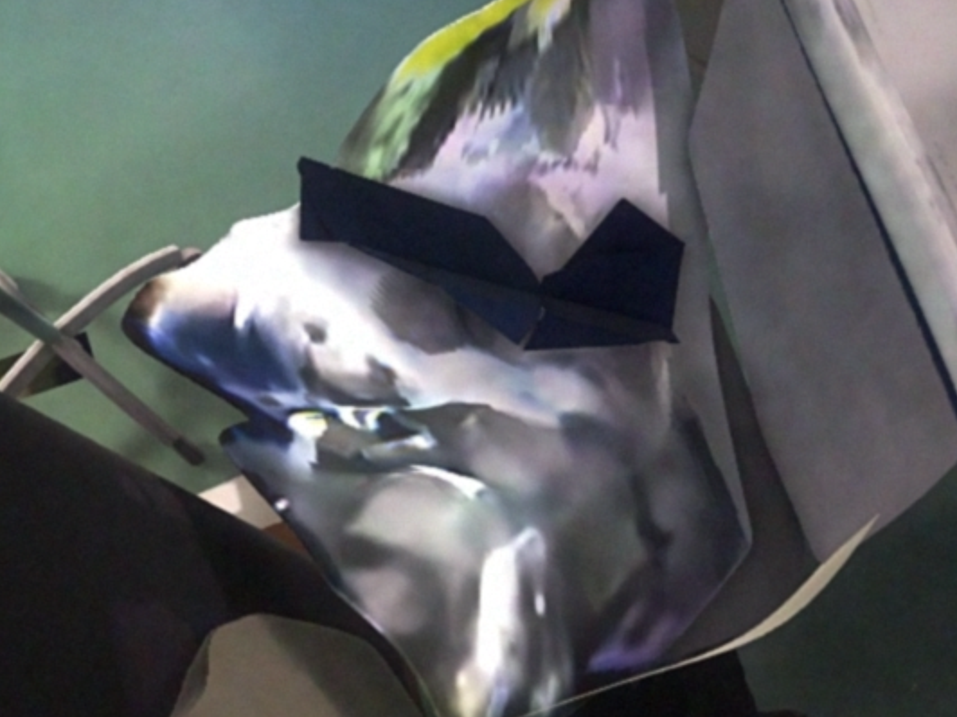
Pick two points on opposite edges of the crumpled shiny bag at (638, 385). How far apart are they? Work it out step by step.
Real size: about 42.9 cm
Endpoints: (388, 77), (811, 598)
Size in pixels = sqrt((811 - 388)^2 + (598 - 77)^2) = 671 px
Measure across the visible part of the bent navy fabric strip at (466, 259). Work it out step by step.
Real size: about 24.5 cm
Endpoints: (298, 238), (677, 287)
Size in pixels = sqrt((677 - 298)^2 + (287 - 238)^2) = 382 px
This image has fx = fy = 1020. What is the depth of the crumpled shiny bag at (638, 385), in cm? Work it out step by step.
Depth = focal length * real size / size in pixels = 1020 * 42.9 / 671 = 65.2 cm
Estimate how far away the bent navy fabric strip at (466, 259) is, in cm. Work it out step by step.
Depth = focal length * real size / size in pixels = 1020 * 24.5 / 382 = 65.4 cm
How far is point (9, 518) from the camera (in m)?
0.330
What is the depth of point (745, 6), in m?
0.540
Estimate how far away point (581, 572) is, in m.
0.602
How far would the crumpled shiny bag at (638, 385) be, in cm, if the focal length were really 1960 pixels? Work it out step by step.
Depth = focal length * real size / size in pixels = 1960 * 42.9 / 671 = 125.3 cm
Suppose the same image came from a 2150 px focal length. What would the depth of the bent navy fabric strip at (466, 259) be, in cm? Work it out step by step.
Depth = focal length * real size / size in pixels = 2150 * 24.5 / 382 = 137.9 cm
